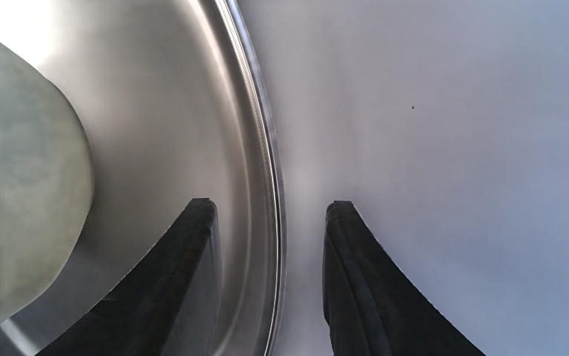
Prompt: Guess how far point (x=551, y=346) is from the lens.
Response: roughly 9.9 centimetres

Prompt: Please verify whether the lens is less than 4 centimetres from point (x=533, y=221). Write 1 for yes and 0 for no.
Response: 0

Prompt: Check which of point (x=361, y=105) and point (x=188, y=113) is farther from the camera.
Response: point (x=188, y=113)

